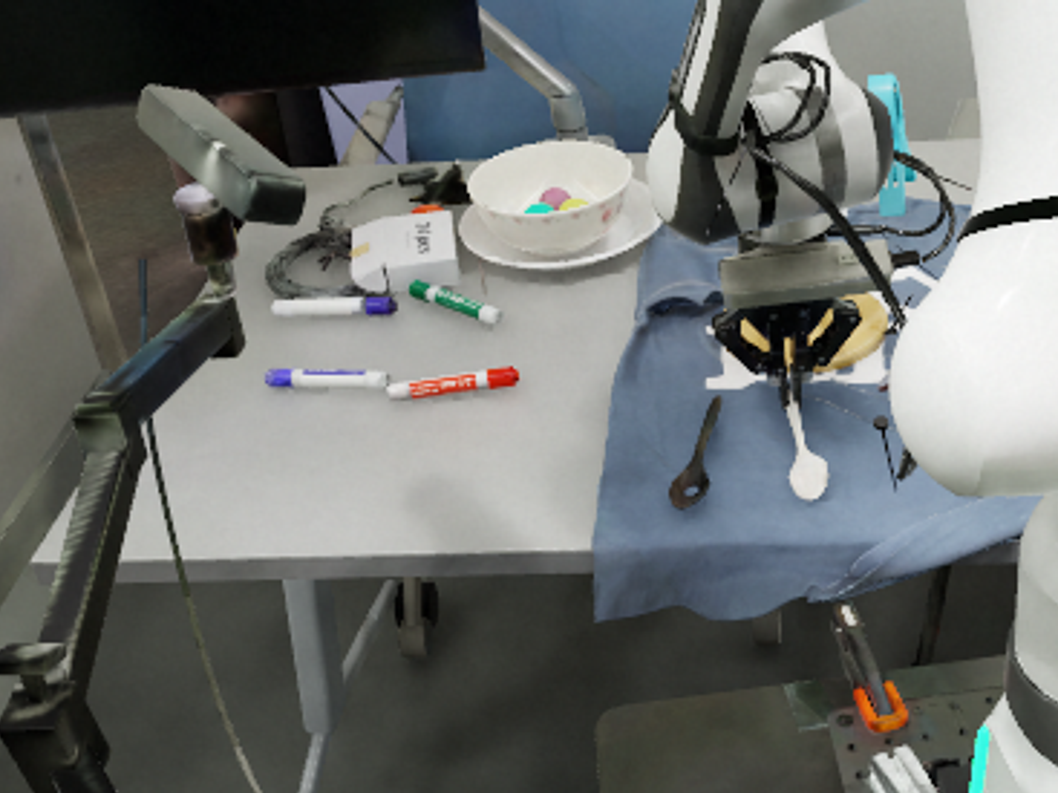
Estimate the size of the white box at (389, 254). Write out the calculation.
Real size ≈ 11.3 cm
Opposite edges: (351, 259), (454, 247)
Size in the image = sqrt((454 - 351)^2 + (259 - 247)^2) = 104 px
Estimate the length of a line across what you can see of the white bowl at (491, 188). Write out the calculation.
Real size ≈ 17.7 cm
Opposite edges: (470, 197), (627, 197)
Size in the image = 627 - 470 = 157 px
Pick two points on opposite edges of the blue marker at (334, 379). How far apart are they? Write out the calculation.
Real size ≈ 9.6 cm
Opposite edges: (291, 379), (389, 379)
Size in the image = 389 - 291 = 98 px
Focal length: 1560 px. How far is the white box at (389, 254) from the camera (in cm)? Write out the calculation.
Distance = focal length * real size / size in the image = 1560 * 11.3 / 104 = 169.5 cm
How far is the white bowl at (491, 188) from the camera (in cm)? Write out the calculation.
Distance = focal length * real size / size in the image = 1560 * 17.7 / 157 = 175.9 cm
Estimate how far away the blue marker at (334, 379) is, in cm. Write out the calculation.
Distance = focal length * real size / size in the image = 1560 * 9.6 / 98 = 152.8 cm
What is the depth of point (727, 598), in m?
1.28
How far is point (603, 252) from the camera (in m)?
1.69
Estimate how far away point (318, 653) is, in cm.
183.5
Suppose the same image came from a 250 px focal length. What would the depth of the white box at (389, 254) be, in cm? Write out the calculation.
Distance = focal length * real size / size in the image = 250 * 11.3 / 104 = 27.2 cm
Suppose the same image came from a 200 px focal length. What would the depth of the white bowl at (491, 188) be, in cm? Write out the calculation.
Distance = focal length * real size / size in the image = 200 * 17.7 / 157 = 22.5 cm
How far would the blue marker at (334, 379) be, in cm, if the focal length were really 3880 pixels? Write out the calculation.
Distance = focal length * real size / size in the image = 3880 * 9.6 / 98 = 380.1 cm
